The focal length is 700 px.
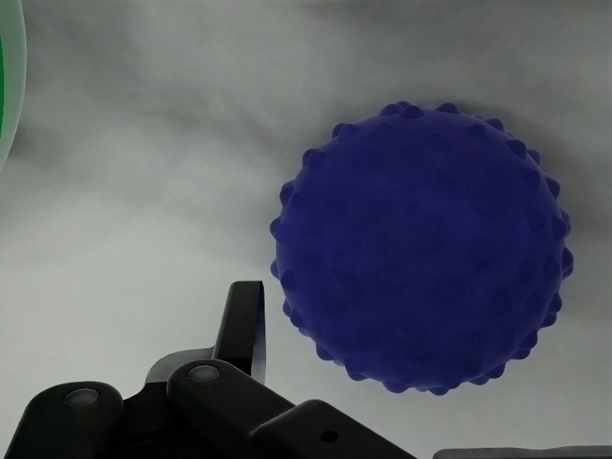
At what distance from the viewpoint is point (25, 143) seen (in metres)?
0.236

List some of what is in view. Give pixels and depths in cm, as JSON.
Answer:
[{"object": "purple ball", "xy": [420, 194], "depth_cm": 16.9}]

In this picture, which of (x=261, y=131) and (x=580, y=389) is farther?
(x=580, y=389)

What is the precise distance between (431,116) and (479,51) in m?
0.053

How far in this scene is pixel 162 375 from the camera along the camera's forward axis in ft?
0.403

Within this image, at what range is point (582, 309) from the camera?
0.852 feet

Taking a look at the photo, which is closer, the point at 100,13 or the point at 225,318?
the point at 225,318

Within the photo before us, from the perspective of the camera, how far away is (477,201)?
0.554 feet

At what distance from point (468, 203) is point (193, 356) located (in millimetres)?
78

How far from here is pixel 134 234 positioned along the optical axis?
0.812 feet

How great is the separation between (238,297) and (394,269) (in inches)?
1.64

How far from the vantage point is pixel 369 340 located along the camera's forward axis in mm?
176

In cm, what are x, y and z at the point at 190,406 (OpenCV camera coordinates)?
(-1.7, 2.7, 10.6)

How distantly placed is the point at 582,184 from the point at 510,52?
0.175ft

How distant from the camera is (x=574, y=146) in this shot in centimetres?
23.9

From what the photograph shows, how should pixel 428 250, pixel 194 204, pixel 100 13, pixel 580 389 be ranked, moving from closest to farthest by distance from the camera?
pixel 428 250
pixel 100 13
pixel 194 204
pixel 580 389

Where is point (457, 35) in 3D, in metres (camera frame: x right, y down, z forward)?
(0.049, -0.063, 0.226)

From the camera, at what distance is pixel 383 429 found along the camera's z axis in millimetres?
276
